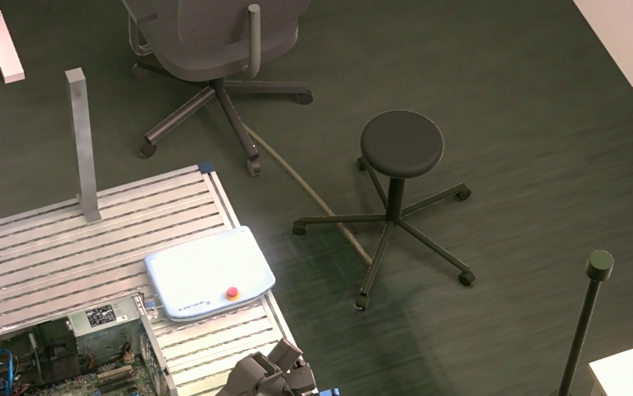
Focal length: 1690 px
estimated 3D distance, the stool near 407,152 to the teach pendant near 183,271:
105 cm
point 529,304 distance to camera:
541 cm
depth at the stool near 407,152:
514 cm
